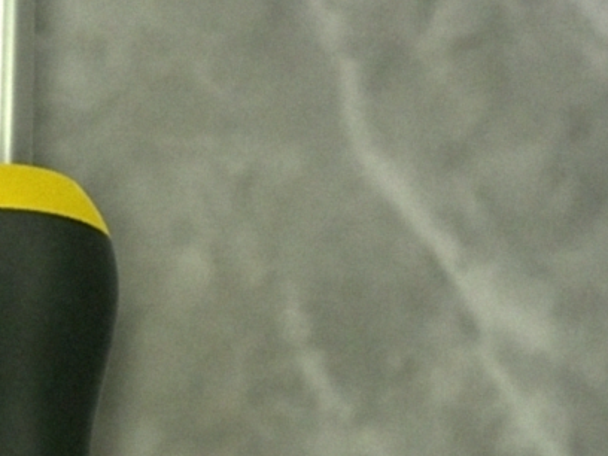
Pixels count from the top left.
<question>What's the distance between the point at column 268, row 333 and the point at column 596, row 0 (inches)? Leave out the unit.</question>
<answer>1.9</answer>
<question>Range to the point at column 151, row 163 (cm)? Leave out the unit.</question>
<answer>17.5</answer>
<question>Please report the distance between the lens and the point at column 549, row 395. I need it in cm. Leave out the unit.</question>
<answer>17.2</answer>
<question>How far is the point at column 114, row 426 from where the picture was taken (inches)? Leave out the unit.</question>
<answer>6.5</answer>
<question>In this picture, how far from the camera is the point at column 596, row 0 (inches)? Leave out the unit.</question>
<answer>7.3</answer>
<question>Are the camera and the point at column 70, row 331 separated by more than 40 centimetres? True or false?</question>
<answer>False</answer>
